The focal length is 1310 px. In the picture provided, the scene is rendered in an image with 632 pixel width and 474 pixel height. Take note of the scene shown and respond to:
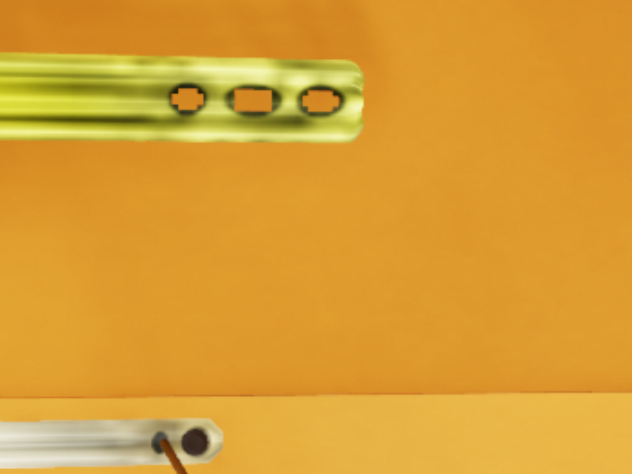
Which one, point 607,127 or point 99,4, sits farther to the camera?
point 607,127

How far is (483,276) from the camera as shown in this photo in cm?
26.5

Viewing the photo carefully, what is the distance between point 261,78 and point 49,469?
0.092 metres

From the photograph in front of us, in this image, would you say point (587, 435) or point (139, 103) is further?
point (587, 435)

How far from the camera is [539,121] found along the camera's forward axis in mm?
264

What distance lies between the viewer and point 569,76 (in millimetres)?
264

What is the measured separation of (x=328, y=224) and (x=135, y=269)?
3.8 cm

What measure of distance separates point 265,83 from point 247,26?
4.4 cm

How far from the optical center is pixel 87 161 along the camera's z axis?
9.80 inches

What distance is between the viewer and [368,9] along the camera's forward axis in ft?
0.838

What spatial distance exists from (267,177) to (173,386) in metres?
0.044

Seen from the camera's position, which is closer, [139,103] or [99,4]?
[139,103]

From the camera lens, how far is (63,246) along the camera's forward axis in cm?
25.0

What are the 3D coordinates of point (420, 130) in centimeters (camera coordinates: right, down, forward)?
(2.1, -2.1, 26.0)

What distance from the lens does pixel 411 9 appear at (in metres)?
0.257

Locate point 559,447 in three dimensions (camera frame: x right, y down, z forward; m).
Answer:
(0.050, 0.044, 0.271)

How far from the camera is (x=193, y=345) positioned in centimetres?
25.6
